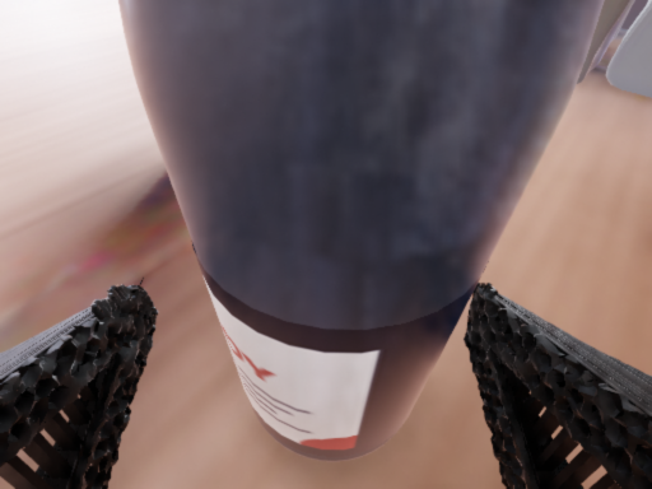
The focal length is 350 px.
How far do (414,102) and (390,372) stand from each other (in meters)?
0.052

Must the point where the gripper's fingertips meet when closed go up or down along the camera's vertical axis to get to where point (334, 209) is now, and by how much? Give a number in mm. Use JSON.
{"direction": "up", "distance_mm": 20}

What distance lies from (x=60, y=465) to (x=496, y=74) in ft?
0.329

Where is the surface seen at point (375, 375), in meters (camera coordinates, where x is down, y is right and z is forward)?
(0.025, 0.009, 0.066)

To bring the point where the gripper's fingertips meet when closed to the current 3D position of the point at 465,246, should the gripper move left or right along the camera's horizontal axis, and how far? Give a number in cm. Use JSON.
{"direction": "right", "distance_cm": 2.3}

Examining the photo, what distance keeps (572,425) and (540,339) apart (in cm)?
1.6

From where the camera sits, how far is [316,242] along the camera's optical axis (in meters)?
0.041

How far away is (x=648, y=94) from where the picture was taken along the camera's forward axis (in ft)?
1.075

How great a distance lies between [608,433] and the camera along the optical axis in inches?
2.16

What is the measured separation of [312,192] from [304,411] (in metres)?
0.063

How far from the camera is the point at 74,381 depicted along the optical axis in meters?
0.070

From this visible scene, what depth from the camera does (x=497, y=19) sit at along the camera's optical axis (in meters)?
0.027

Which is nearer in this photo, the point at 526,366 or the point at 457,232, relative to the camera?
the point at 457,232

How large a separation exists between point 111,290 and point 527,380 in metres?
0.096

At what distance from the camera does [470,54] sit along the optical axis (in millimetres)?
28

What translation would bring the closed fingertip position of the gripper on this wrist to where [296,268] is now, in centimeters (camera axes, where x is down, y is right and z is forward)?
(-1.4, 0.1, -5.7)

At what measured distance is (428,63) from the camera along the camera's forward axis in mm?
28

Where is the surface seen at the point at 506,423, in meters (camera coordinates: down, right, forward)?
(0.043, 0.043, 0.084)

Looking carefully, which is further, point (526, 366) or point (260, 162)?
point (526, 366)

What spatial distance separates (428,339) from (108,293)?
73mm

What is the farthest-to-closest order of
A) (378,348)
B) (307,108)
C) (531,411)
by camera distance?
(531,411) > (378,348) > (307,108)

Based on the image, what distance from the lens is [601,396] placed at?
0.056m

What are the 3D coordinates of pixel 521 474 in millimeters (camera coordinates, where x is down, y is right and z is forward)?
(51, 44, 78)

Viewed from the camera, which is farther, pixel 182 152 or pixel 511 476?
pixel 511 476

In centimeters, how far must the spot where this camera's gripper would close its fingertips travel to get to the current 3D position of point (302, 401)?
3.1

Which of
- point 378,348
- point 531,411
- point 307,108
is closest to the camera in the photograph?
point 307,108

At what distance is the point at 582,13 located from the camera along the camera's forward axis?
32 mm
